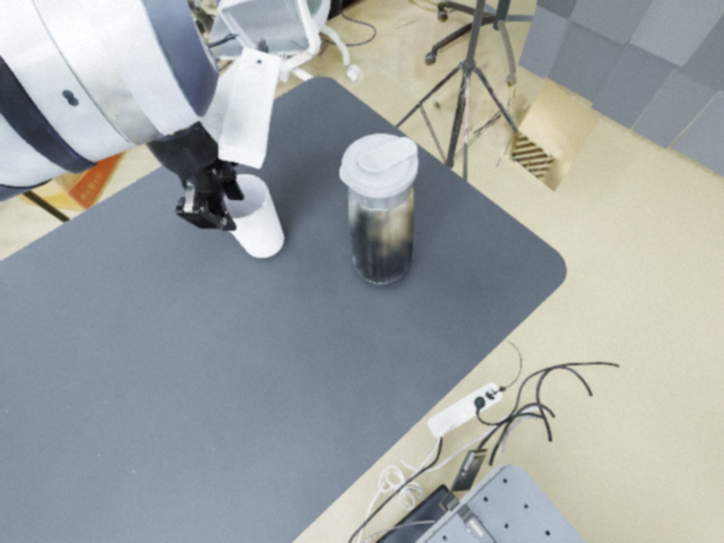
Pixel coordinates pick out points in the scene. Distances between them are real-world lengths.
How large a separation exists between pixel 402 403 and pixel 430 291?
7.04 inches

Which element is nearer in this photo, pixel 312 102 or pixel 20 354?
pixel 20 354

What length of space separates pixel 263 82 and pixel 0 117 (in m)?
0.224

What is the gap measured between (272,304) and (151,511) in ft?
1.027

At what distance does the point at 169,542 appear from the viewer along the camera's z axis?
47.4cm

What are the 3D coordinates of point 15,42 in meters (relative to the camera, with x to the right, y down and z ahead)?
(-0.169, -0.111, 0.183)

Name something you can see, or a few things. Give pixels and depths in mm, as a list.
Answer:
- tall lidded container (388, 250): 518 mm

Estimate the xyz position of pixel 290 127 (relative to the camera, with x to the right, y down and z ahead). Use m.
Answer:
(-0.151, -0.302, 0.790)

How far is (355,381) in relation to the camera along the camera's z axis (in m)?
0.549

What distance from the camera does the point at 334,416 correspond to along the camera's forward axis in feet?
1.736

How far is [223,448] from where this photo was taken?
1.704 feet

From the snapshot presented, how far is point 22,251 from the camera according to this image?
689mm

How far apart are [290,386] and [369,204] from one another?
29.4 cm

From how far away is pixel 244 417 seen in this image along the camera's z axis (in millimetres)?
536

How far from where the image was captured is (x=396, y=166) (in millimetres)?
418

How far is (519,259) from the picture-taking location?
2.036ft

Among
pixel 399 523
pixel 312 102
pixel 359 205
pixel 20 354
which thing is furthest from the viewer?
pixel 399 523

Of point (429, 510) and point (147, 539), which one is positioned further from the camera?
point (429, 510)
